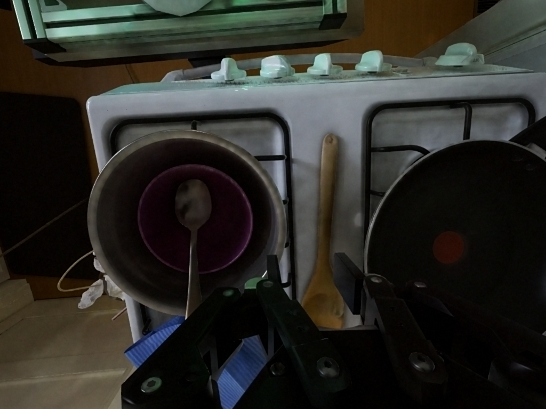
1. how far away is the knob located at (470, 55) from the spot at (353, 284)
about 40.6 cm
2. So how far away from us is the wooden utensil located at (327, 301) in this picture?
about 37.3 cm
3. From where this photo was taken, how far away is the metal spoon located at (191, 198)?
about 29.8 cm
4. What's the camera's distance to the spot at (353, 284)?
about 13.4 cm
